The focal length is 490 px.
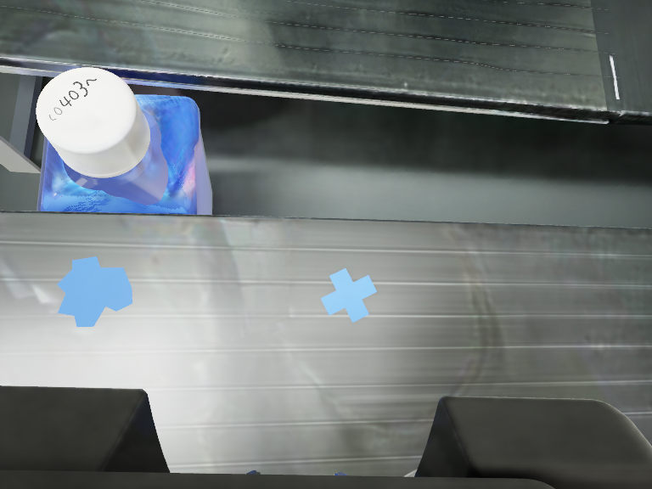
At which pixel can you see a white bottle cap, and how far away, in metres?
(108, 132), 0.199 metres

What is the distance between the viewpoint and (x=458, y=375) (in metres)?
0.230

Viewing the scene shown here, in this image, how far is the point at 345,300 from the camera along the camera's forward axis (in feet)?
0.754

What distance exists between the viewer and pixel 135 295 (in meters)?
0.216

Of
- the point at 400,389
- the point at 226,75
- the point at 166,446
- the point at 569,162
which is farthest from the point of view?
the point at 569,162

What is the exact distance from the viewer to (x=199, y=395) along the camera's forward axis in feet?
0.690

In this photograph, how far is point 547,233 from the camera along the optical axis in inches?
10.03

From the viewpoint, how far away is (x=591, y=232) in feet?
0.850

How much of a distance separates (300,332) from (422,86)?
14.7 cm

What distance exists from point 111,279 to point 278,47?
0.144 meters

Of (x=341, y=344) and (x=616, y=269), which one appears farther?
(x=616, y=269)

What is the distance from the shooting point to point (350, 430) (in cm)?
21.6

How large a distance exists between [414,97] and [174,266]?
154mm

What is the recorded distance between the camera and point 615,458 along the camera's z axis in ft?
0.148

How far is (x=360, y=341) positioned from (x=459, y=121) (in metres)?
0.286

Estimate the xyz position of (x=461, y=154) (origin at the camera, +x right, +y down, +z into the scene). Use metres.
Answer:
(0.120, -0.080, 0.436)

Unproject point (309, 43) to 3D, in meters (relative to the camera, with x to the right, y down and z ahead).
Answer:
(-0.009, -0.107, 0.263)

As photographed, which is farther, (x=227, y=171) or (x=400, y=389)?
(x=227, y=171)
